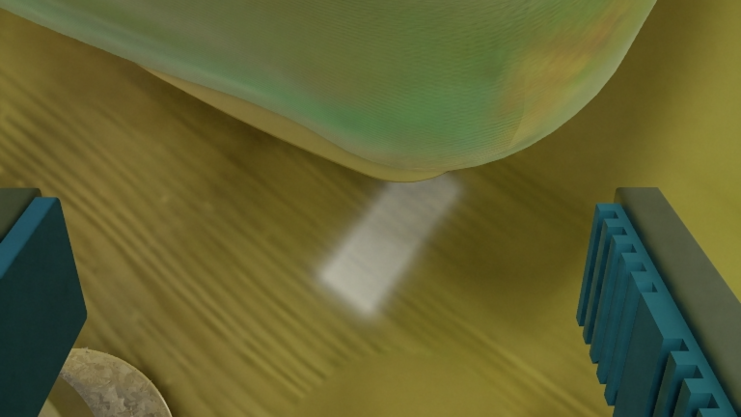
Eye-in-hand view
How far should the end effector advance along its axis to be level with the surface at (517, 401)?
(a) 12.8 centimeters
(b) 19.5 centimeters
(a) 12.8 centimeters
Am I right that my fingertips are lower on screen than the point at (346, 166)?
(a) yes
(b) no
(a) yes
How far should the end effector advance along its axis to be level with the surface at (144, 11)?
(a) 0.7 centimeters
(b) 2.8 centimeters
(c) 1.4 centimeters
(b) 2.8 centimeters
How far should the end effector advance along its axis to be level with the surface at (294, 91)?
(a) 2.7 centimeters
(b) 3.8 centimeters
(a) 2.7 centimeters
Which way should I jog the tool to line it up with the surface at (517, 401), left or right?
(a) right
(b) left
(a) right
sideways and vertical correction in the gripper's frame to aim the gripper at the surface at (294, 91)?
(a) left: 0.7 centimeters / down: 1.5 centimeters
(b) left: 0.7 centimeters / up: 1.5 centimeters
(b) left: 0.7 centimeters / up: 1.5 centimeters
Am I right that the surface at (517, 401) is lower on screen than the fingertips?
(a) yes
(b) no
(a) yes
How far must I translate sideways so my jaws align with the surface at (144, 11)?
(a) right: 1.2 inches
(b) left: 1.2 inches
(b) left: 1.2 inches
